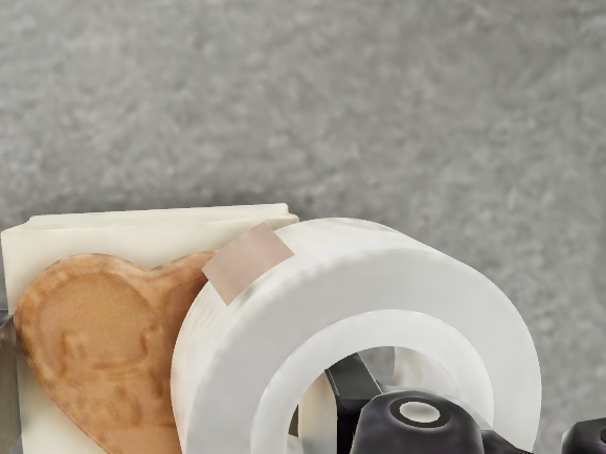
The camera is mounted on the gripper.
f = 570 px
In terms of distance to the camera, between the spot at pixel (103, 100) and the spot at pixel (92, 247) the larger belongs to the spot at pixel (103, 100).
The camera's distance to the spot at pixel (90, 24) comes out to 11.7 centimetres.
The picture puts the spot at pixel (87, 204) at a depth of 12.6 centimetres.
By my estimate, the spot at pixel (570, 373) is 15.2 centimetres from the camera.
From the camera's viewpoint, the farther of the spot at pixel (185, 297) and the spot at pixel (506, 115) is the spot at pixel (506, 115).
